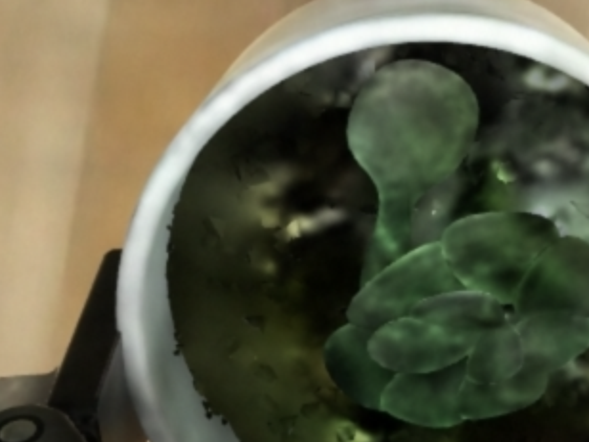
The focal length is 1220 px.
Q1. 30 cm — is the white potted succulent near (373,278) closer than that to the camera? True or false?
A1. True.

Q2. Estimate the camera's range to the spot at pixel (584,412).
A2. Around 18 cm.

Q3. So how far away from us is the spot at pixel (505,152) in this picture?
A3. Around 17 cm.

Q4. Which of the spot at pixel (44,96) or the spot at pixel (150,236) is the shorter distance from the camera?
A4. The spot at pixel (150,236).

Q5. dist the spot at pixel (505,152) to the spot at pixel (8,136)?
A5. Around 15 cm.

